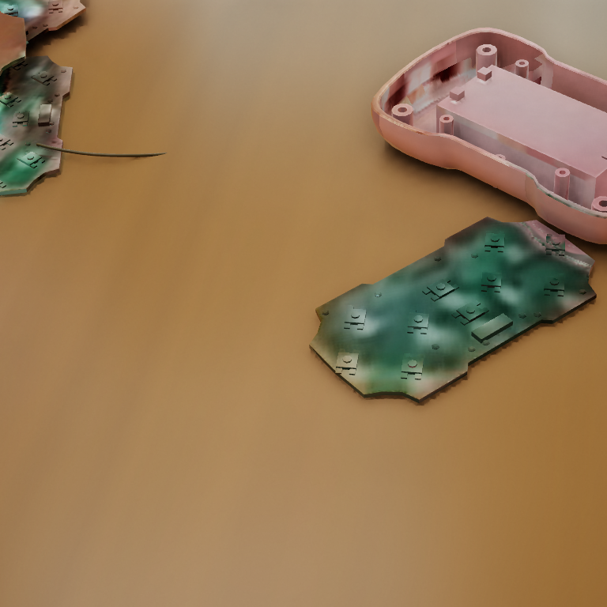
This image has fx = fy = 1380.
Question: Which is further into the scene, the spot at x=334, y=299 or the spot at x=9, y=144?
Answer: The spot at x=9, y=144.

Question: How much distance separates the camera from the spot at x=575, y=287, in centimetres?
Answer: 33.8 centimetres.

Question: Compute the depth of the spot at x=586, y=99 in camera coordinates. Measure in centimetres.
Answer: 38.7 centimetres.

Question: Checking: how far is the spot at x=394, y=385 from my camera right now, in centimetres?
Answer: 31.7 centimetres.

Question: What's the range from the camera to the spot at x=2, y=7, in centimetres?
Answer: 45.0 centimetres.

Question: how far the spot at x=9, y=144 from the spot at x=575, y=287
Measure in centimetres.
Answer: 16.8 centimetres.

Question: Distance, the spot at x=586, y=99 to the spot at x=2, y=7, in centimetres?
Answer: 19.3 centimetres.

Question: Please report the distance between the lens and the spot at x=574, y=231. Measure in centimetres.
Answer: 34.7 centimetres.

